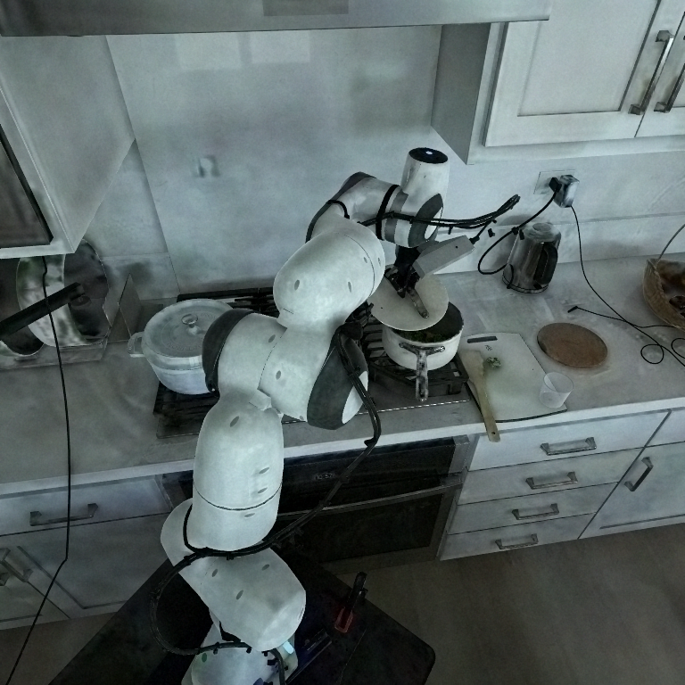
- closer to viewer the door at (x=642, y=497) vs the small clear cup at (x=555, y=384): The small clear cup
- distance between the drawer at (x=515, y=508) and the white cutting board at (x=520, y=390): 0.5 m
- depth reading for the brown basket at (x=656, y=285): 1.4 m
